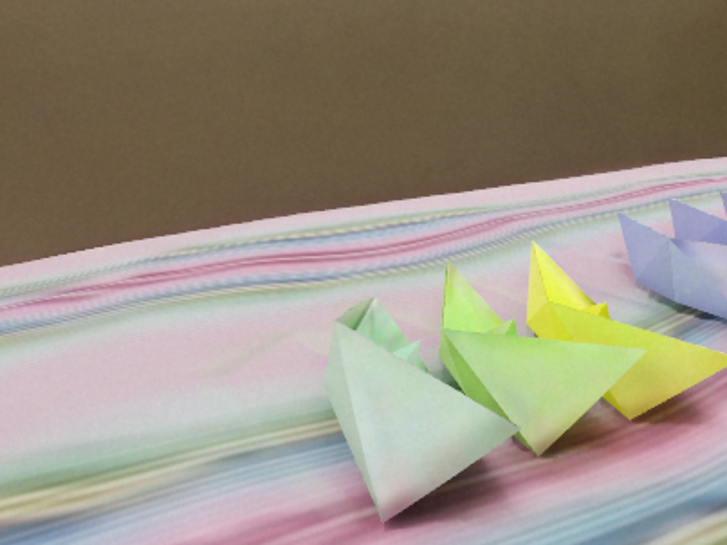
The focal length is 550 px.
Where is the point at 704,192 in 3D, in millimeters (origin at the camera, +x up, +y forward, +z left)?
(51, 306, -219)

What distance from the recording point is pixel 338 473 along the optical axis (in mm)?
117

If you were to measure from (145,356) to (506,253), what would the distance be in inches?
5.63

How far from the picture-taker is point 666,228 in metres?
0.243

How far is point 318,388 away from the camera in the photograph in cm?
15.1

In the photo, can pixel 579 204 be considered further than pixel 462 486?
Yes

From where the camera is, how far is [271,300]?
8.60 inches

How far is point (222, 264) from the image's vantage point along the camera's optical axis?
0.266m

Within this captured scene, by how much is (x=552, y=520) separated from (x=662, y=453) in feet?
0.118

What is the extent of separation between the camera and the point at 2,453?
0.446 feet

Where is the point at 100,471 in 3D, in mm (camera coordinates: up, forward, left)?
(-39, 126, 49)

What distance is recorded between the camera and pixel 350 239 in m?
0.283

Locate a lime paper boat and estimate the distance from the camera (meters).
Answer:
(567, 388), 0.111 meters

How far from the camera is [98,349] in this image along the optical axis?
19.3 cm

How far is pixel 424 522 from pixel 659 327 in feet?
0.353

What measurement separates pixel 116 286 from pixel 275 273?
0.063m
